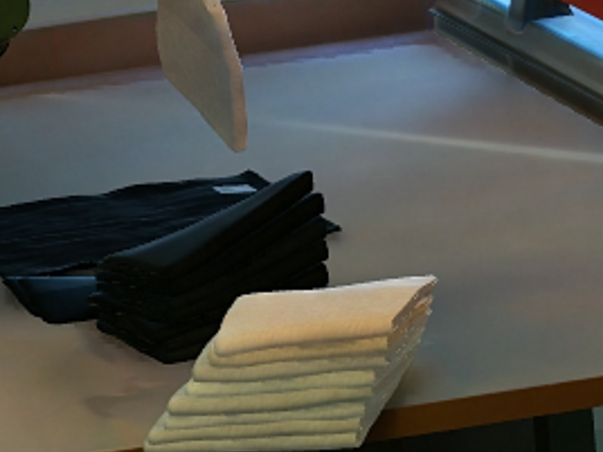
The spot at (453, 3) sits 556 centimeters from the camera.
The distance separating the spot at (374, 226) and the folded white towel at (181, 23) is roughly 32 centimeters.
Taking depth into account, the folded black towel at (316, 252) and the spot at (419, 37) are 132 centimeters apart.
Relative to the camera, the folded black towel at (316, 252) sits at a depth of 429 centimeters.
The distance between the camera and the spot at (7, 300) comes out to 453 centimeters.
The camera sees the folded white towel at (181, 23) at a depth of 451 centimeters.
